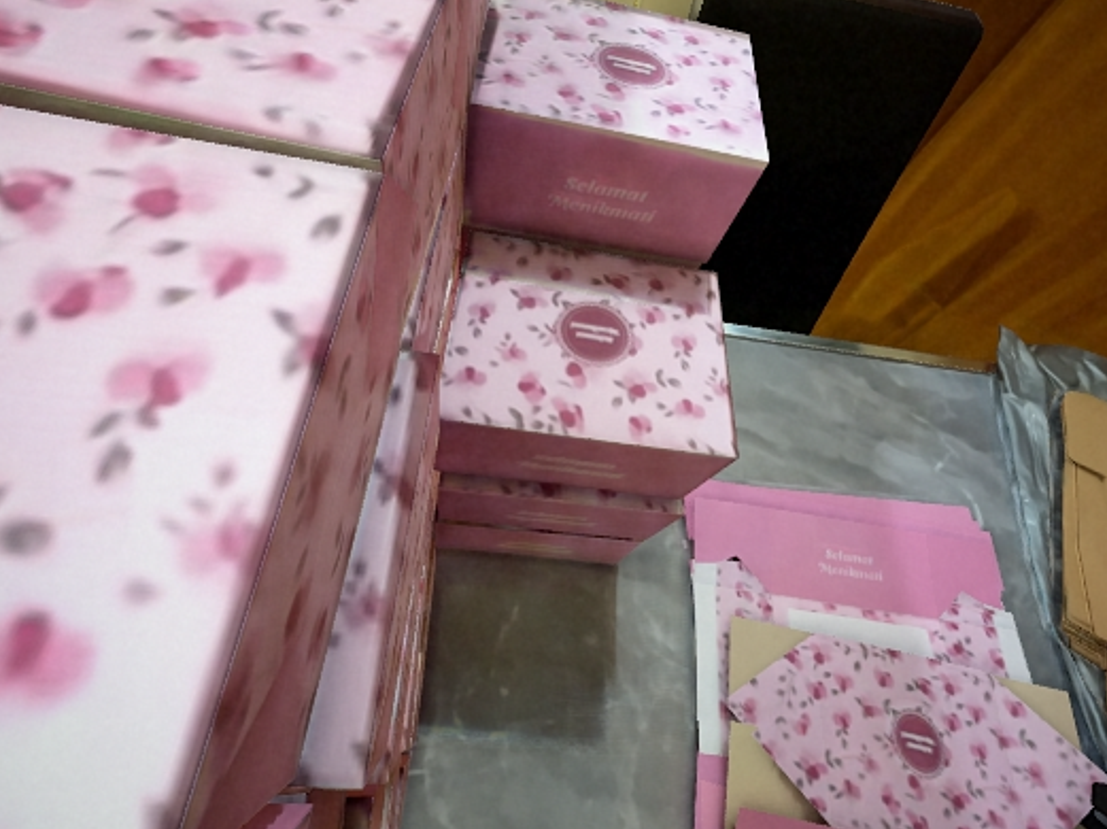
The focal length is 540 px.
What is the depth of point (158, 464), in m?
0.08
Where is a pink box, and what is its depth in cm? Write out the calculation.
Pixel: (583, 513)
Endpoints: (438, 494), (673, 520)
Span in the image = sqrt((673 - 438)^2 + (520 - 494)^2) = 236 px
Actual span ≈ 14.1 cm
Distance = focal length * actual span / span in the image = 540 * 14.1 / 236 = 32.3 cm
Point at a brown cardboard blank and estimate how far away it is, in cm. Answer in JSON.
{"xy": [1069, 574], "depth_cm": 47.2}
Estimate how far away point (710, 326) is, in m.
0.29
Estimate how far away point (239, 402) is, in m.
0.09
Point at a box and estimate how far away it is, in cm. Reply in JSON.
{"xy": [413, 332], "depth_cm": 17.9}
